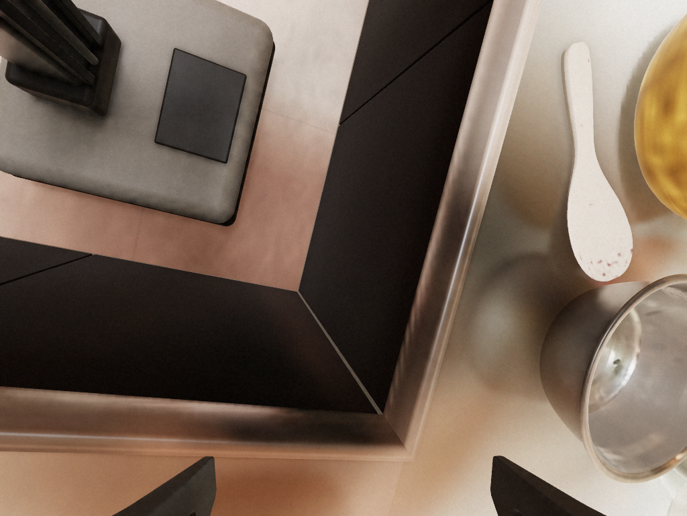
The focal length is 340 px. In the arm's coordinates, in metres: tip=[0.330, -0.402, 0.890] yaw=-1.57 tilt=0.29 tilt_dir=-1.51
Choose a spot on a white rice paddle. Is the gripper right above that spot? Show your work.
White rice paddle: pixel (595, 254)
Spot straight below the gripper: (252, 235)
Gap right in the picture ≈ 0.275 m
Gap up in the picture ≈ 0.042 m (measured in the arm's xy plane; from this camera angle, the point appears below the landing spot)
Picture right, in the arm's axes = (cos(yaw), sin(yaw)) = (cos(-1.57), sin(-1.57)) = (0.001, -1.000)
Picture up, in the arm's axes = (-sin(yaw), cos(yaw)) = (1.000, 0.001)
Move = gap right * picture right + gap up * picture up = 0.275 * (0.001, -1.000) + 0.042 * (1.000, 0.001) = (0.042, -0.275) m
New position = tip + move = (0.330, -0.402) + (0.042, -0.275) = (0.372, -0.677) m
Length of the move = sqrt(0.042^2 + (-0.275)^2) = 0.278 m
Lined up (within 0.02 m)? 0.278 >= 0.02, so no
